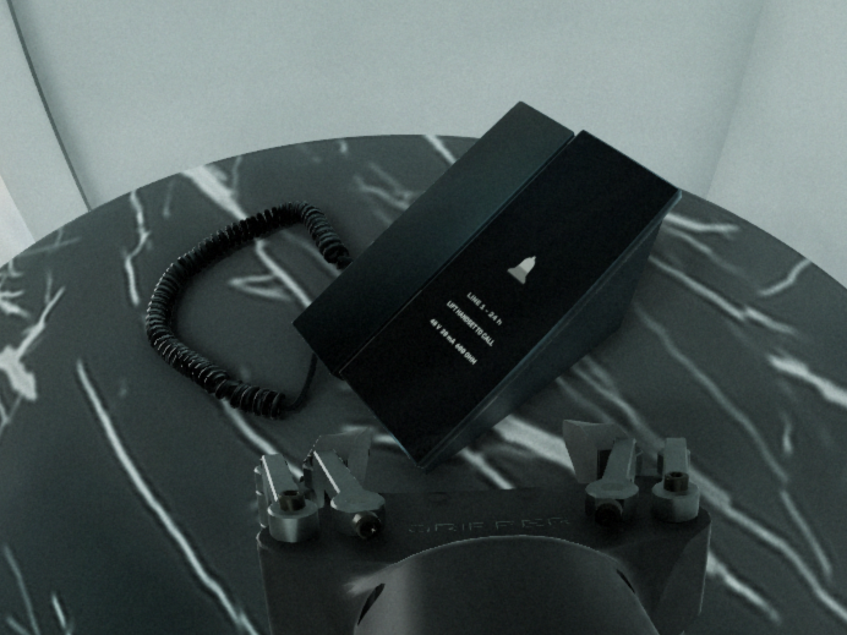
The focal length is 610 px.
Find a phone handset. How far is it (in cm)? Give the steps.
Location: (392, 272)
Edges: (314, 354), (543, 113)
Size in the image = sqrt((543 - 314)^2 + (354 - 113)^2) = 332 px
Real size ≈ 19.0 cm
Depth = focal length * real size / size in the image = 610 * 19.0 / 332 = 34.9 cm
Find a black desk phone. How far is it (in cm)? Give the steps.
Location: (575, 279)
Edges: (391, 436), (656, 173)
Size in the image = sqrt((656 - 391)^2 + (436 - 173)^2) = 373 px
Real size ≈ 19.1 cm
Depth = focal length * real size / size in the image = 610 * 19.1 / 373 = 31.2 cm
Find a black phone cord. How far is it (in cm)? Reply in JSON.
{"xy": [187, 267], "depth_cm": 38.9}
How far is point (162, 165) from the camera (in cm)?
72.6
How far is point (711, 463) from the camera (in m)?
0.30
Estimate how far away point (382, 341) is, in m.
0.32
